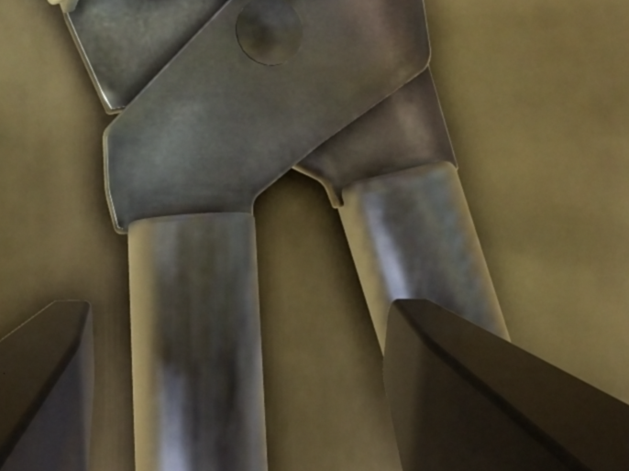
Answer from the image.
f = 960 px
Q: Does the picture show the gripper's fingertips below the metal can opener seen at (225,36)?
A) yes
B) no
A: A
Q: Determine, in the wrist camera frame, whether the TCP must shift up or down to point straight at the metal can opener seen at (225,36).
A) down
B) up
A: B
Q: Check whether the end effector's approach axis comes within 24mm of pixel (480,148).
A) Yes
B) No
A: B
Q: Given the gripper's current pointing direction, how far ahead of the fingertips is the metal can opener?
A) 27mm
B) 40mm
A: A
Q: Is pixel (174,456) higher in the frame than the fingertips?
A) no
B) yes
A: A
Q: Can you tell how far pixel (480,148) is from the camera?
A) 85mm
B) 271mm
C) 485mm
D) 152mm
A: D
